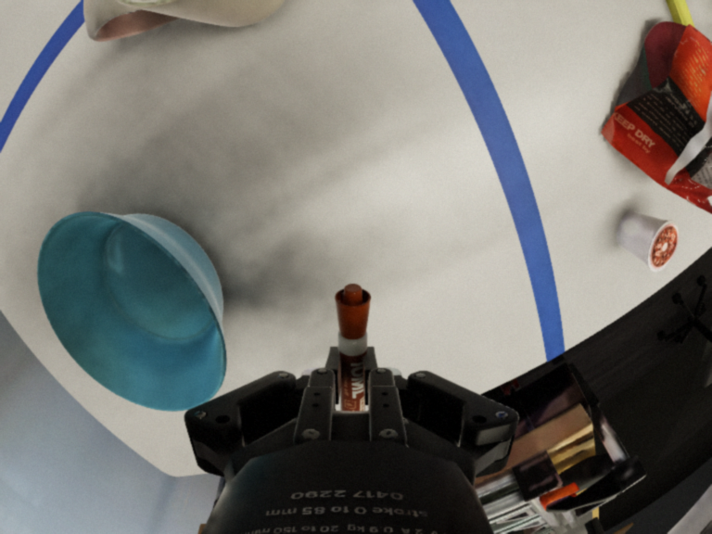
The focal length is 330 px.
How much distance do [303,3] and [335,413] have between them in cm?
23.0

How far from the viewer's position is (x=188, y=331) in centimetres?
26.6

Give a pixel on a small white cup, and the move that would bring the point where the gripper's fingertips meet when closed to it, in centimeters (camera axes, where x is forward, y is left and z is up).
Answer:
[639, 235], offset (0.4, -24.1, 8.6)

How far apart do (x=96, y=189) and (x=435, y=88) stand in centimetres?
27.3

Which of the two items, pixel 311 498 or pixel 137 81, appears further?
pixel 137 81

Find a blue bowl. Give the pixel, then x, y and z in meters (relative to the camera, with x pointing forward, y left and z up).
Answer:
[150, 316], at (0.259, 0.190, -0.046)

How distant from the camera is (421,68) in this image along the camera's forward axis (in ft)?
0.591

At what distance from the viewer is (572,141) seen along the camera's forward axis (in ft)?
0.650

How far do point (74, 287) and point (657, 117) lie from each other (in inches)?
19.30

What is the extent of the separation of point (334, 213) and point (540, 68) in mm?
184

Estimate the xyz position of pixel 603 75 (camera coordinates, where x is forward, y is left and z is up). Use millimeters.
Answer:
(172, -193, 149)

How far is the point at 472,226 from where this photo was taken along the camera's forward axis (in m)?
0.230

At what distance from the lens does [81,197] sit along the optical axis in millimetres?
209

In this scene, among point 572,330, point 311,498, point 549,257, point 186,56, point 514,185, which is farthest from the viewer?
point 572,330

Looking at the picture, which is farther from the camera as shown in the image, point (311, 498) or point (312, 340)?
point (312, 340)

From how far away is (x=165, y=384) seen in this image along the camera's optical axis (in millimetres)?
242

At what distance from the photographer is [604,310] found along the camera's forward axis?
0.270 meters

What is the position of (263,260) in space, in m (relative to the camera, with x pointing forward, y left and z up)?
(0.240, 0.069, 0.005)

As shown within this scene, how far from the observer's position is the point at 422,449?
97 millimetres
